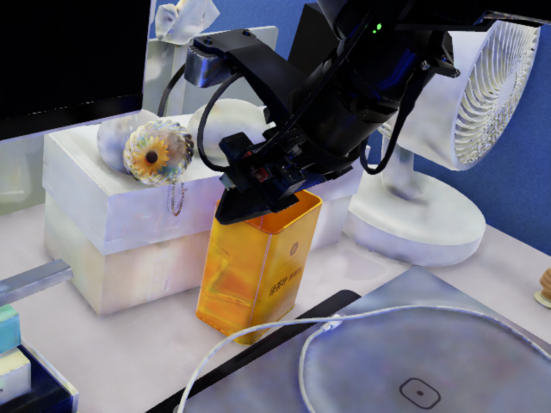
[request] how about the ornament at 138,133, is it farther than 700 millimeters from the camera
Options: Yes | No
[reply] No
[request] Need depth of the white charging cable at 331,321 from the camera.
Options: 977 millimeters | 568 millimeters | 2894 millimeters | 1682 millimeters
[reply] 568 millimeters
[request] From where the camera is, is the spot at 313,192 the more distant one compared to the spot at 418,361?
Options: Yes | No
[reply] Yes
